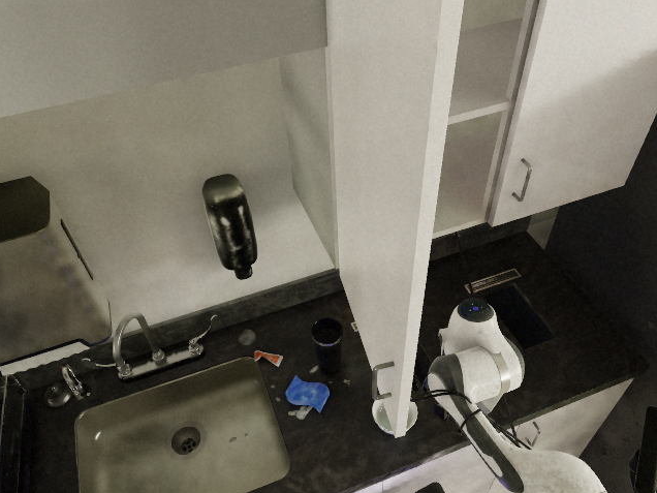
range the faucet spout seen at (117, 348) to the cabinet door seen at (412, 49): 1.13m
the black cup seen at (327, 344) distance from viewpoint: 1.45m
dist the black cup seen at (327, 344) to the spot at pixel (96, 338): 0.58m
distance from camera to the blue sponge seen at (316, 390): 1.51m
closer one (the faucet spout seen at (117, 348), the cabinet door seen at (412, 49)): the cabinet door
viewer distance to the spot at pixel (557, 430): 1.68m
